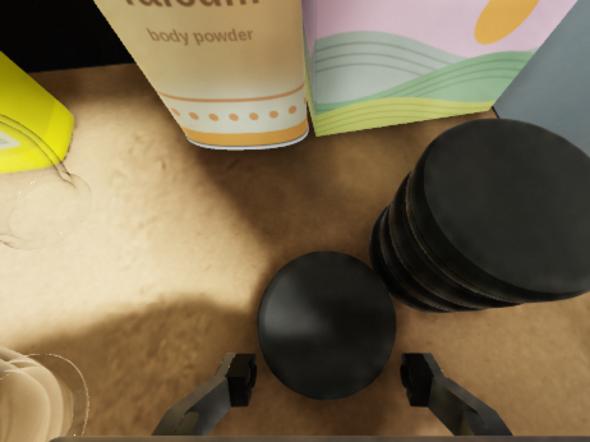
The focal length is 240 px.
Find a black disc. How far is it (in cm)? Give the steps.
Location: (307, 318)
Edges: (293, 391), (359, 259)
Size in the image = √((359 - 293)² + (391 - 259)²) = 148 px
Physical size ≈ 7.6 cm
Distance = focal length × physical size / size in the image = 240 × 7.6 / 148 = 12.3 cm
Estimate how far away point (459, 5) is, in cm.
13.1
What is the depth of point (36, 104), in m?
0.169
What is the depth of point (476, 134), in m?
0.099
